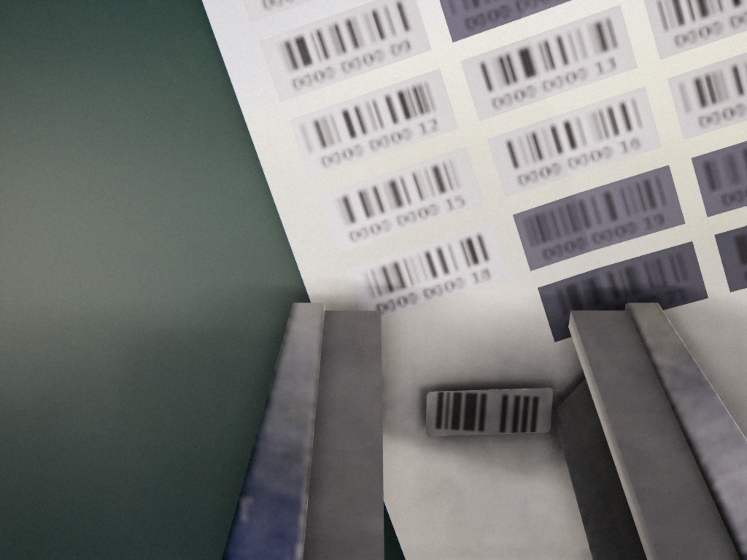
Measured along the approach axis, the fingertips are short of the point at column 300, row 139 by 1.8 cm.
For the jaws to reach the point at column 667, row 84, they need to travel 2.6 cm right, 3.5 cm up and 1.8 cm forward.
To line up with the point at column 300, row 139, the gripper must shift left.
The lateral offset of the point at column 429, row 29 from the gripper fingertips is 0.6 cm left.
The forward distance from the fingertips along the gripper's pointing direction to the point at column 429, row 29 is 2.3 cm.
